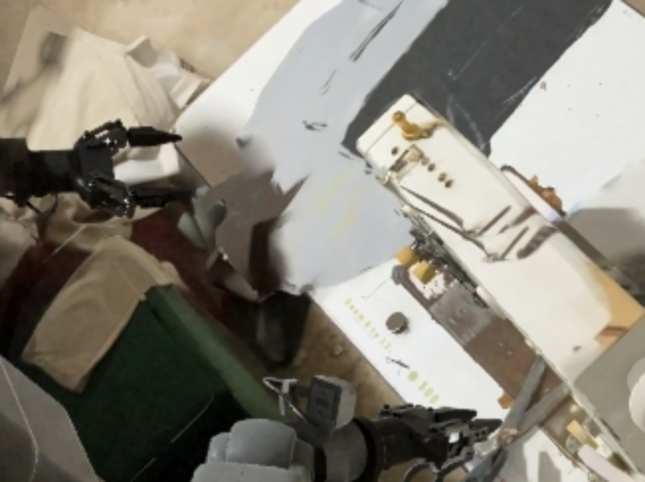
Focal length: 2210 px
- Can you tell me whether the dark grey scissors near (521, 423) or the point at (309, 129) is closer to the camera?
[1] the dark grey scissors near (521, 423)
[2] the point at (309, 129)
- [1]
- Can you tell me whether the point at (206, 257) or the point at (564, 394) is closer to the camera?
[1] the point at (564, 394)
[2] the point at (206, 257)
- [1]
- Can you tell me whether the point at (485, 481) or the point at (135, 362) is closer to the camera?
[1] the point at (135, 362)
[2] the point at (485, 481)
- [2]
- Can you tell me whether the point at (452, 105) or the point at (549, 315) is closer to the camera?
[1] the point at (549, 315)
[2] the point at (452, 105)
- [1]
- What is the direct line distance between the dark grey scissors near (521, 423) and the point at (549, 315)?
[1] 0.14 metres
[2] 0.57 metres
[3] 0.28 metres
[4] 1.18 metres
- [3]
